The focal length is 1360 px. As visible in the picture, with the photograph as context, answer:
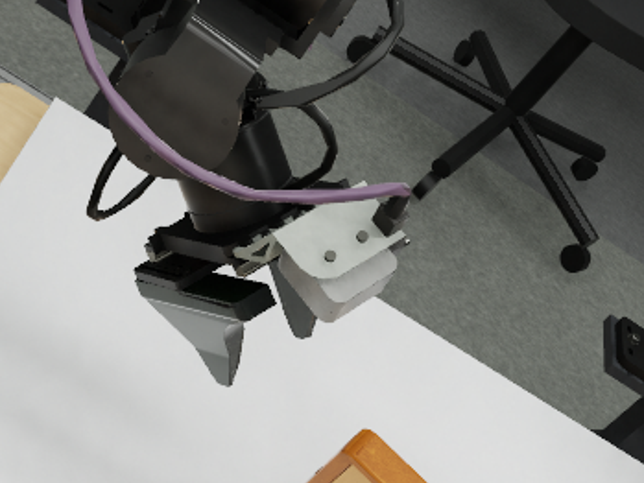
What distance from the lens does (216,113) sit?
595mm

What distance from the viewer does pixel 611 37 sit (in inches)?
91.25

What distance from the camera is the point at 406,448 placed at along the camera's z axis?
3.391 ft

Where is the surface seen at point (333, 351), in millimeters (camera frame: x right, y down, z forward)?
(9, 86, 1062)

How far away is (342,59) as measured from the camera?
2.694m

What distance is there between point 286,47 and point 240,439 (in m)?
0.360

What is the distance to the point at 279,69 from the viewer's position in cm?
252.9

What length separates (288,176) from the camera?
70.1 cm

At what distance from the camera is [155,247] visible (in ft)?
2.377

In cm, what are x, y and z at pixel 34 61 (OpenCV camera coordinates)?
(-43.9, -27.5, 211.7)

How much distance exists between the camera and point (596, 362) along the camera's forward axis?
248.0 cm

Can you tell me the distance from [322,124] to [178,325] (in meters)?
0.162

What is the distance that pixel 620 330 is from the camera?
132.0cm

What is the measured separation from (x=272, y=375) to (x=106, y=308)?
0.134 meters

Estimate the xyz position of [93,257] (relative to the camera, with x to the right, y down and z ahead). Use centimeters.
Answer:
(-16.2, 1.1, 97.9)
